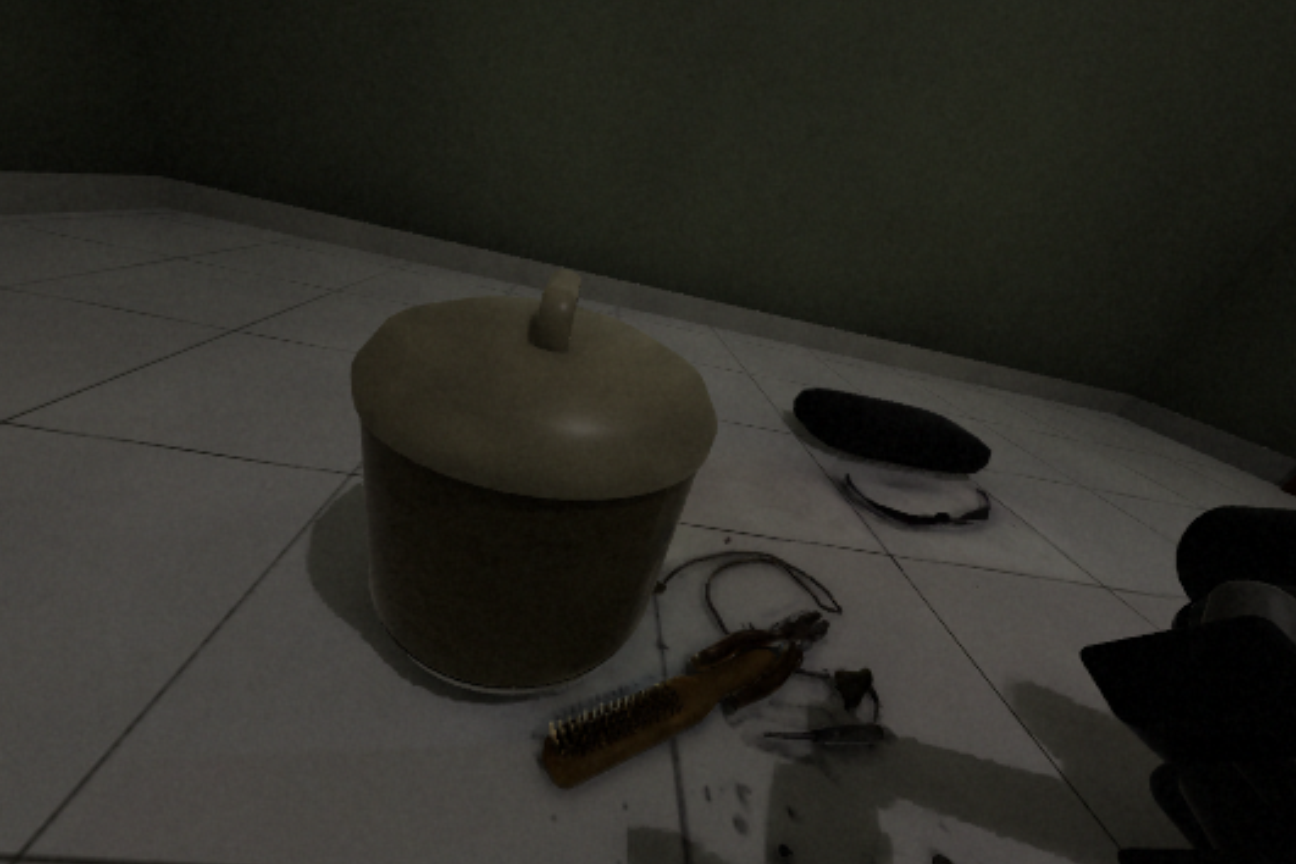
To fit around the lidded cylindrical appliance, the fingers should spread 0.237 m.
Relative to the camera, the lidded cylindrical appliance sits at a depth of 0.258 m.
The wooden wire brush appears at a camera distance of 0.378 m.
